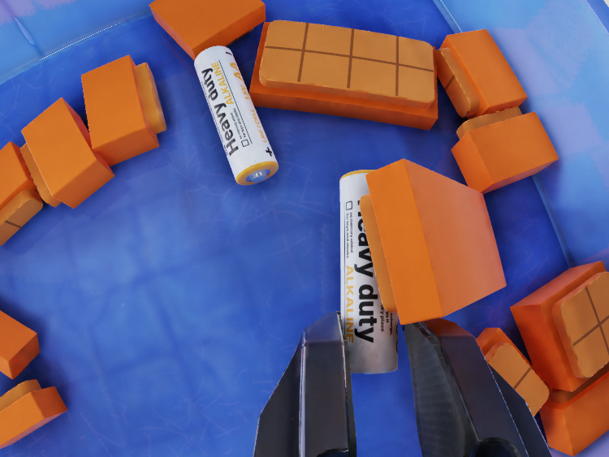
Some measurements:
[request] Is the arm lined up on the small orange brick located at 520,149, give or take 3 cm? Yes or no?
[reply] no
[request] Could you work out how far sideways the hand must move to line up with the square orange brick located at 221,11 in centimeters? Reply in plain English.
[reply] Centering the tool tip on the square orange brick located at 221,11 calls for a sideways translation of 4.8 cm left.
[request] How far ahead of the fingertips is the small orange brick located at 520,149, measured along the gripper's pointing direction in centimeters? Reply in plain English.
[reply] Only counting the approach direction, the small orange brick located at 520,149 is forward of the fingertip plane by 3.9 cm.
[request] Question for the scene: gripper goes 3 cm ahead in its facing direction — is the square orange brick located at 221,11 still beyond it? Yes or no?
[reply] yes
